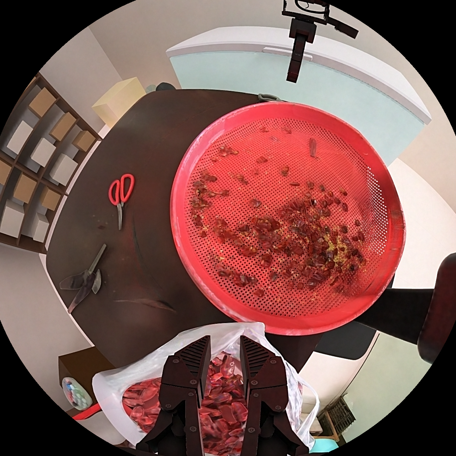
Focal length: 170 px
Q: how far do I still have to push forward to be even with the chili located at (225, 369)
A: 3.9 cm
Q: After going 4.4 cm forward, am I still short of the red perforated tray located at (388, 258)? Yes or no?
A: yes
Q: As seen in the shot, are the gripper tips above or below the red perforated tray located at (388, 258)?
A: below
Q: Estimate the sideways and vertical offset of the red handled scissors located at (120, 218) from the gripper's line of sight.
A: left 28.2 cm, up 17.4 cm
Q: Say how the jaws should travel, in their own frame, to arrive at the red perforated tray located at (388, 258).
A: right 33.6 cm, up 6.7 cm, forward 8.7 cm
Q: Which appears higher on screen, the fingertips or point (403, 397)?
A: the fingertips
